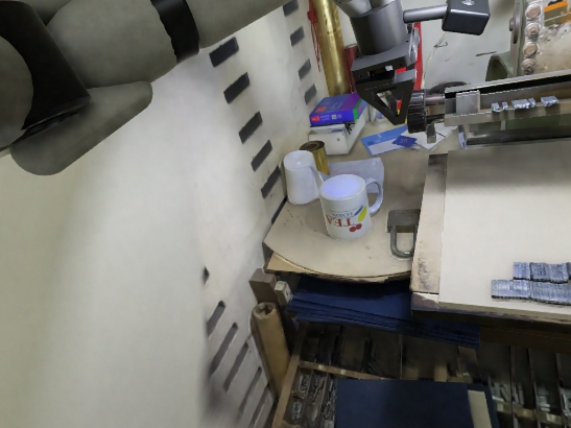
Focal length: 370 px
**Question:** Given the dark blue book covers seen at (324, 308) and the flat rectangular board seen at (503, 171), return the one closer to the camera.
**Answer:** flat rectangular board

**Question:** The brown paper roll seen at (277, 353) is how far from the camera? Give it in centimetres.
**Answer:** 72.4

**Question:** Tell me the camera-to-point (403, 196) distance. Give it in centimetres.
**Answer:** 76.7

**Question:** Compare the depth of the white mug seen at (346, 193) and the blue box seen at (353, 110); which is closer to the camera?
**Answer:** white mug

